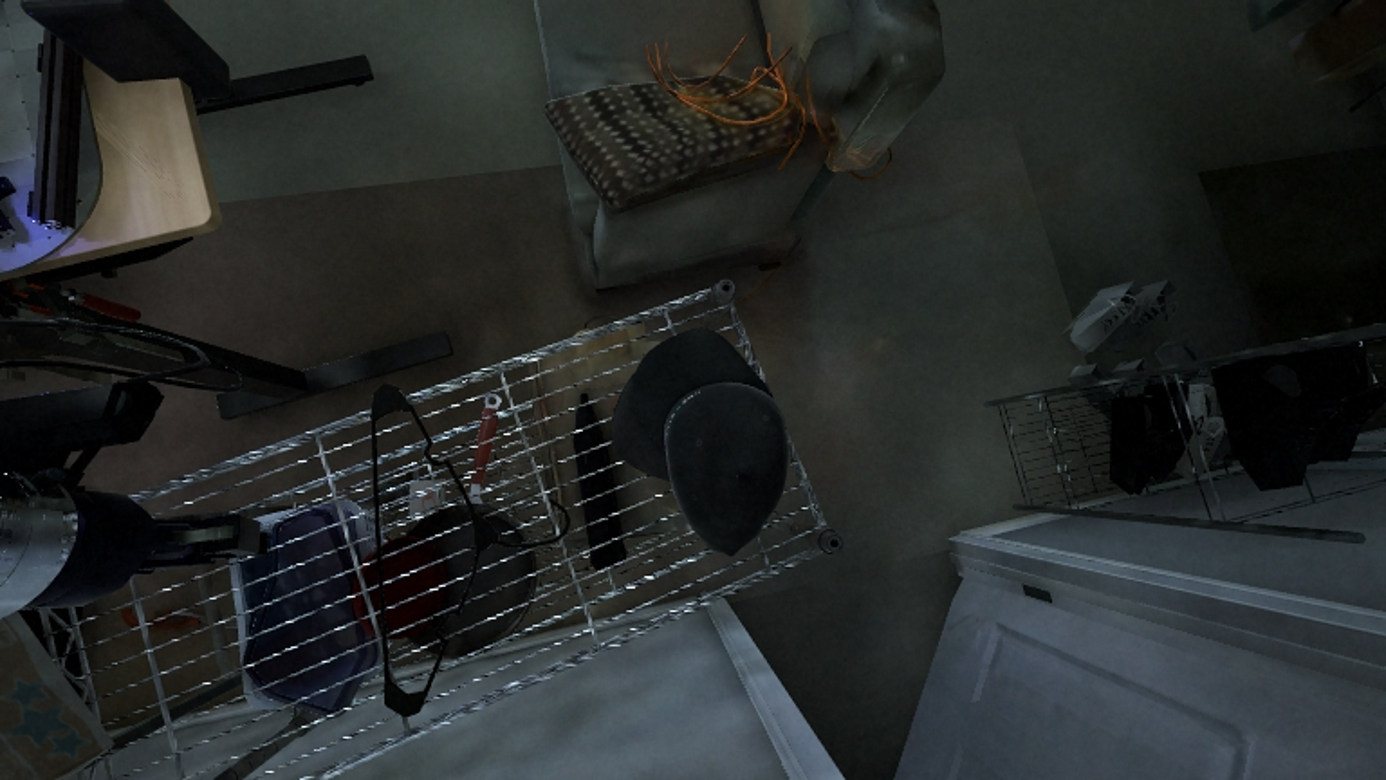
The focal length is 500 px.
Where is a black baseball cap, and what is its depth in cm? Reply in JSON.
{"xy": [729, 436], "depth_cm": 53.7}
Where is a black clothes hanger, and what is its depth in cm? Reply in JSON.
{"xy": [388, 403], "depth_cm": 64.0}
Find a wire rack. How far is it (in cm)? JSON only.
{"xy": [271, 750], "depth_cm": 76.2}
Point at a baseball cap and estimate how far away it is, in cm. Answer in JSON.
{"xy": [627, 446], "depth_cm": 65.6}
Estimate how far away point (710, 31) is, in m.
1.395
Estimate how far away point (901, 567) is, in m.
1.692
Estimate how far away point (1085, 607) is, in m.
1.214
